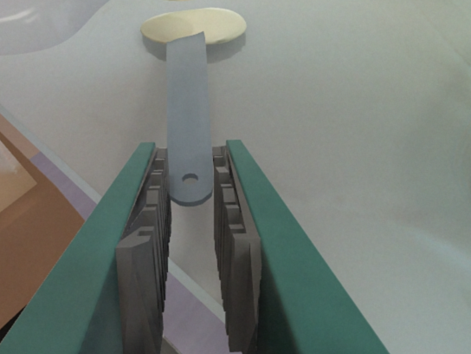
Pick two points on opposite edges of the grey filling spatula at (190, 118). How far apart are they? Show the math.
Physical size ~ 1.6 cm
Opposite edges: (167, 120), (209, 118)
Size in pixels = sqrt((209 - 167)**2 + (120 - 118)**2) = 42 px
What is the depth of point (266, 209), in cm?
4.6
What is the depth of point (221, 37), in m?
0.182
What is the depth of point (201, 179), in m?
0.083
